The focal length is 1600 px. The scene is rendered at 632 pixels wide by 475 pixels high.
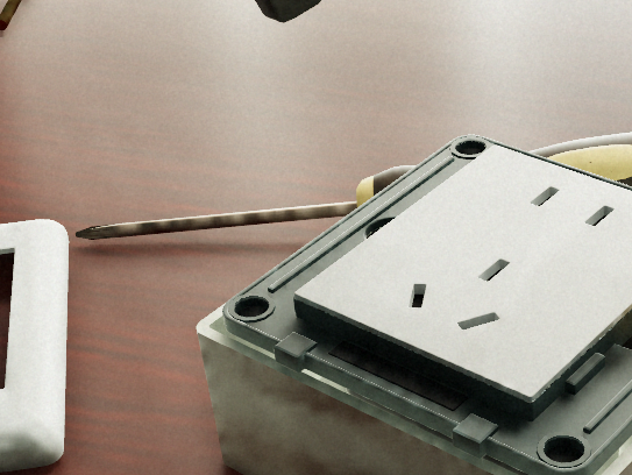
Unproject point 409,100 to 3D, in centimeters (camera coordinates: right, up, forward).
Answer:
(2.6, 3.8, 44.5)

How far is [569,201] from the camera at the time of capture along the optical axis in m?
0.32

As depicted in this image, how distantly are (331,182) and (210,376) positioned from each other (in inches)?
4.42

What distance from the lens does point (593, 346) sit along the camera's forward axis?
11.03 inches

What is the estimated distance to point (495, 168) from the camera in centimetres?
33.0

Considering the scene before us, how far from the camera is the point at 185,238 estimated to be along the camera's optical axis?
39.6 cm

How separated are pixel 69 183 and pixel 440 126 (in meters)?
0.10

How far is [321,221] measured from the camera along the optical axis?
39.7 cm

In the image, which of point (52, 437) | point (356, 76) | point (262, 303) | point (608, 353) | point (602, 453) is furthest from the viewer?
point (356, 76)

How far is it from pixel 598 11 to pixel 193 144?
5.32 inches

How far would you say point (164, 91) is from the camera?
0.46m

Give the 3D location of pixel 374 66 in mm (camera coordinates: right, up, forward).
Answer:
(17, 50, 463)

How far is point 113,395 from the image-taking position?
1.138ft

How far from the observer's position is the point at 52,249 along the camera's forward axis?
0.38m

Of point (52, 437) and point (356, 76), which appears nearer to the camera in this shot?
point (52, 437)

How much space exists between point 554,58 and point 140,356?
167mm

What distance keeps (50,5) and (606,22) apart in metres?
0.18

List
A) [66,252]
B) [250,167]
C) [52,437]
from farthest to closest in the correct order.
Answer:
[250,167] → [66,252] → [52,437]

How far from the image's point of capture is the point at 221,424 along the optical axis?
0.32 meters

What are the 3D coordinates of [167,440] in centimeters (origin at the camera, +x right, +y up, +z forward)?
(-3.1, -4.2, 33.3)

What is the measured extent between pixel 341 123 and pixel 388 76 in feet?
0.10

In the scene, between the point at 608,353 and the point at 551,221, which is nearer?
the point at 608,353
